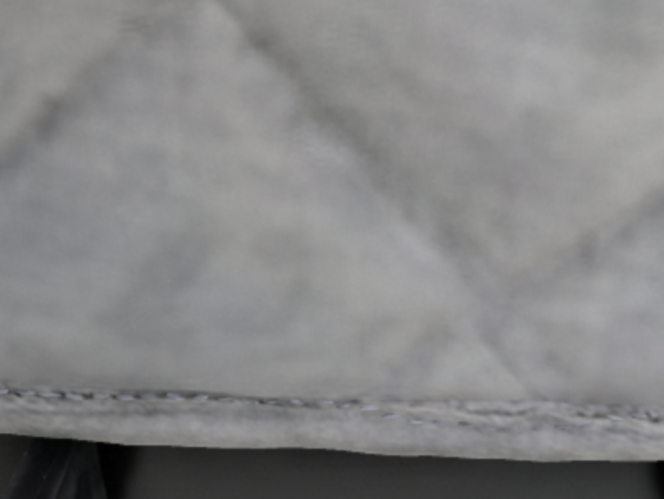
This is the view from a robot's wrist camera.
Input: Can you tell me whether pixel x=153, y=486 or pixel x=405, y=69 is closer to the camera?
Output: Pixel x=405, y=69.
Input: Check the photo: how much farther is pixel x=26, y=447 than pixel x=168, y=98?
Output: 1.4 inches.
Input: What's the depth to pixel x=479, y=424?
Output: 4.6 inches.
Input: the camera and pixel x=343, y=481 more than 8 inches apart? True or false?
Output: False.
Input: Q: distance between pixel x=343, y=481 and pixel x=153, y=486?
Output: 1.1 inches.
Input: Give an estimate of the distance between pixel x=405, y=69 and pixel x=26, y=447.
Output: 3.2 inches.
